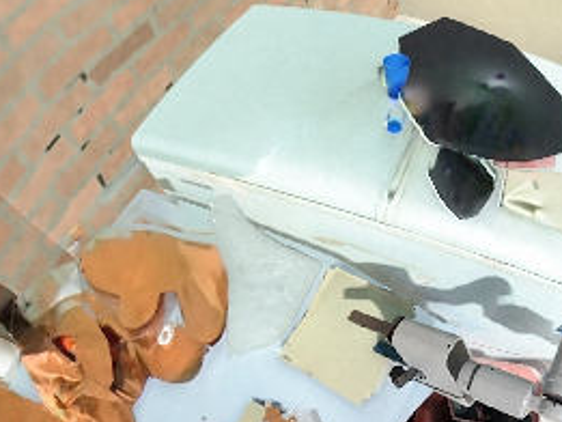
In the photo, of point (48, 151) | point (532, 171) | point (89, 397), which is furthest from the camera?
point (48, 151)

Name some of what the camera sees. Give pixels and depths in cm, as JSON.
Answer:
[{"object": "crumpled clear plastic bag", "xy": [281, 276], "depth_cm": 73.5}]

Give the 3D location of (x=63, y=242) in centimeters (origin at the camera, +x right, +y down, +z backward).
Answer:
(-60.3, 6.0, -105.1)

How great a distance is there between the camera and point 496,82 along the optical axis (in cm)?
75.6

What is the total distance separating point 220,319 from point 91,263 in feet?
1.25

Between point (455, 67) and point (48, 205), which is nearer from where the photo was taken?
point (455, 67)

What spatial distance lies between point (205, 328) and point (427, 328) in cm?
43.4

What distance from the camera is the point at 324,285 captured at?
29.66 inches

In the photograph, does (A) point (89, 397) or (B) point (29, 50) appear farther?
(B) point (29, 50)

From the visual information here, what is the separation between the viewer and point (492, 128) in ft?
2.24

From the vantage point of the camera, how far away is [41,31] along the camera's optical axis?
79.1 centimetres

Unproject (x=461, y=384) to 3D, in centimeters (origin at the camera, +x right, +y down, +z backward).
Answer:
(23.1, 22.0, -46.6)

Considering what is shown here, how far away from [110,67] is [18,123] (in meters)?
0.28

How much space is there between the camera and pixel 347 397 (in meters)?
0.63

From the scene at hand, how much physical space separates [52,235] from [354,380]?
856 millimetres

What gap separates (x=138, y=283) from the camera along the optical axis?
84.3 centimetres

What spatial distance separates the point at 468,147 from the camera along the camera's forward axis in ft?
2.20

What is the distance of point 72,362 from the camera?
766 mm
